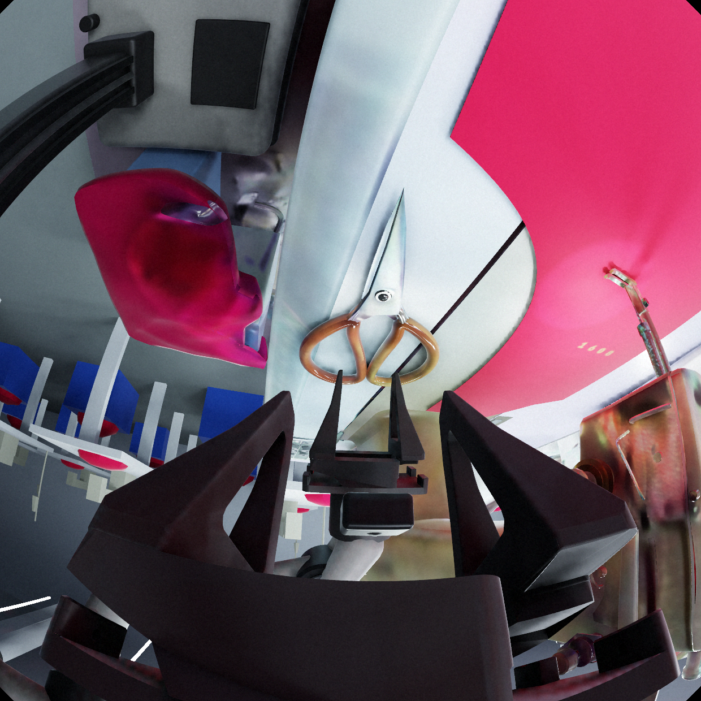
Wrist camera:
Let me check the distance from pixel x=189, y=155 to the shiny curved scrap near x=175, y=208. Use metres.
around 0.307 m
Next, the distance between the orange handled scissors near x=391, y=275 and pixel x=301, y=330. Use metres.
around 0.108 m
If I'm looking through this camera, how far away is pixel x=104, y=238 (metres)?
around 0.577 m
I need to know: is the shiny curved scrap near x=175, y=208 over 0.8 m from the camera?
nope
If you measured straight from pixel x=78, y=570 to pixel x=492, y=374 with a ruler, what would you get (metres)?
around 0.337 m
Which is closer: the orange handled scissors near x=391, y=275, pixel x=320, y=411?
the orange handled scissors near x=391, y=275
